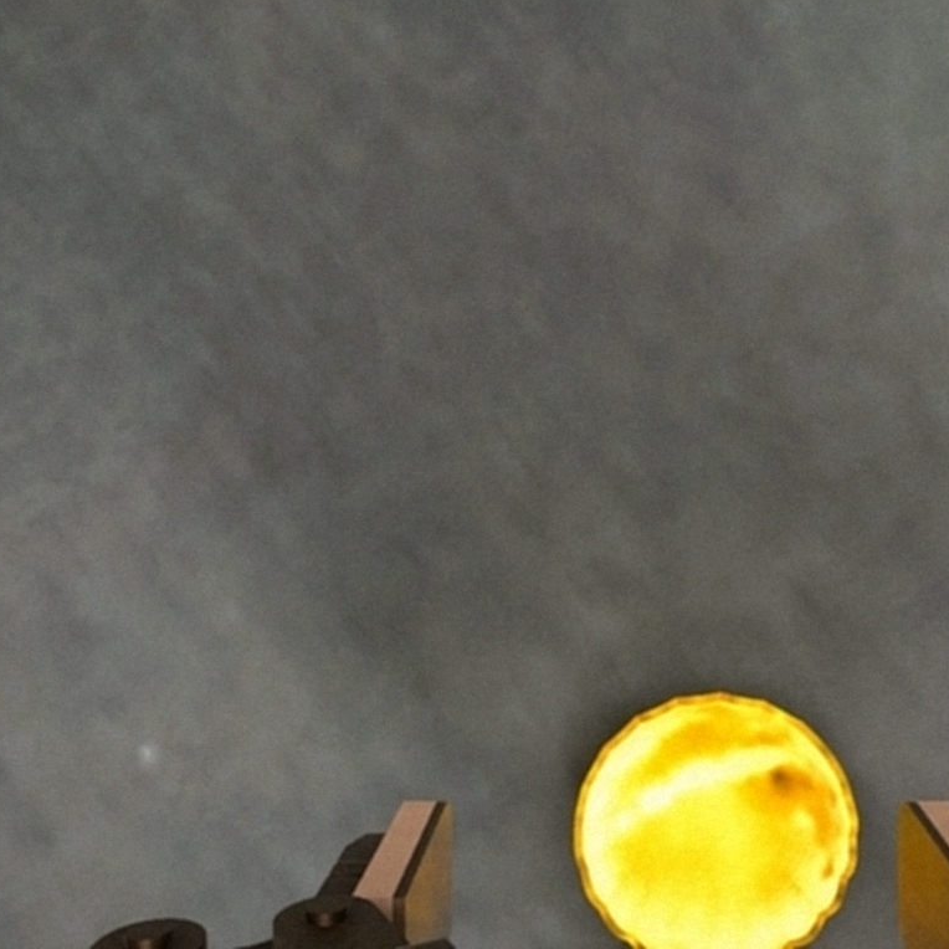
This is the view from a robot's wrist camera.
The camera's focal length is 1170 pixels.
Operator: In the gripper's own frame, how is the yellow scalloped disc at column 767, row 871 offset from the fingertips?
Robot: Right by 1.8 cm / down by 1.6 cm / forward by 3.3 cm.
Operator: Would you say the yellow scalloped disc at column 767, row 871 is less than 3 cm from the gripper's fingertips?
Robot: Nope.
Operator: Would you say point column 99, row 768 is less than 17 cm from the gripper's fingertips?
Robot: Yep.
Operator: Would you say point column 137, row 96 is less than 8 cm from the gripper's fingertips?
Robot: Nope.
